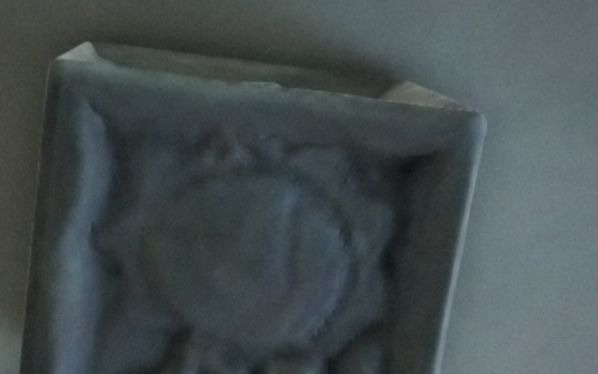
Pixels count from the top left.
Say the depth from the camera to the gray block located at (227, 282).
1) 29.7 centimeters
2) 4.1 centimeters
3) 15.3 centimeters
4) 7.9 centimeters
3)
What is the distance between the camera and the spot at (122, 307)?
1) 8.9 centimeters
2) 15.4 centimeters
2)
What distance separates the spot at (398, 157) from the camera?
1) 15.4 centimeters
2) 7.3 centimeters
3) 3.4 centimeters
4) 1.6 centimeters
1)
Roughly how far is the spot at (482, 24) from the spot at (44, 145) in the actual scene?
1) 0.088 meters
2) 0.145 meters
1)
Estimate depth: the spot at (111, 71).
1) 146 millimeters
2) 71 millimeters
1)
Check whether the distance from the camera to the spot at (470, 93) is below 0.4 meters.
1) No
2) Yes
2)
